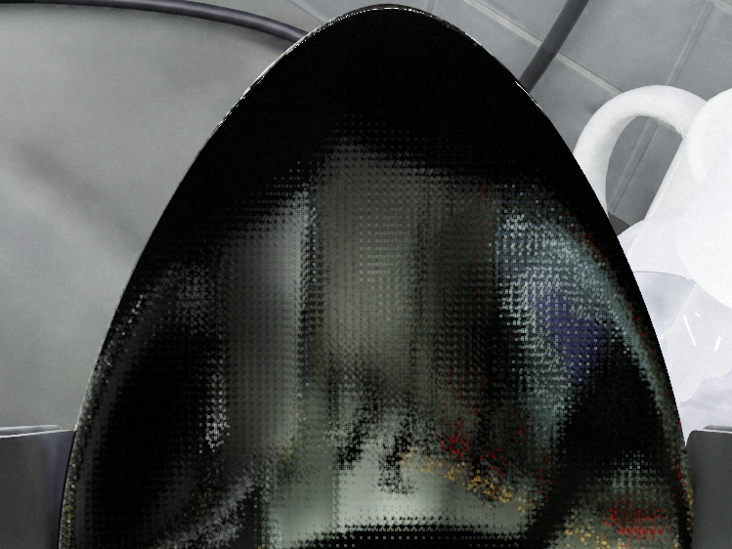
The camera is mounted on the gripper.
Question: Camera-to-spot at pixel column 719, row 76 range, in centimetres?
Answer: roughly 38.5 centimetres

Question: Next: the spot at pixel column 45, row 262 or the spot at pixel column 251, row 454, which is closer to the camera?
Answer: the spot at pixel column 251, row 454

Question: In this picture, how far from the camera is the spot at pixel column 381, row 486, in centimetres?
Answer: roughly 11.3 centimetres

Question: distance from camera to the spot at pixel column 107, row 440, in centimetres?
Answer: roughly 9.8 centimetres

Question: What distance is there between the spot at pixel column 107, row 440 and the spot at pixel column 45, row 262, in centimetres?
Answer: roughly 28.0 centimetres

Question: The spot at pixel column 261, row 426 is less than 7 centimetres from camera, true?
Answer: no

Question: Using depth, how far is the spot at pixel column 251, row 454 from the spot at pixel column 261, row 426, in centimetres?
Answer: roughly 0.3 centimetres

